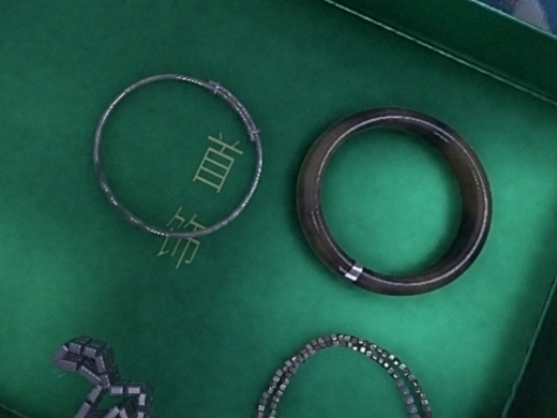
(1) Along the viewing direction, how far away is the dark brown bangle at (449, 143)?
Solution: 21.8 centimeters
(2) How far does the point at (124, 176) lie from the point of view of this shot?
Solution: 18.9 centimeters
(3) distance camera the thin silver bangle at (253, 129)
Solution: 20.3 centimeters
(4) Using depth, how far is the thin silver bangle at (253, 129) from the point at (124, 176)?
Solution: 5.7 centimeters
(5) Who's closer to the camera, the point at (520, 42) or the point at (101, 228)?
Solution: The point at (101, 228)
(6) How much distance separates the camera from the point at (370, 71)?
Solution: 22.4 centimeters
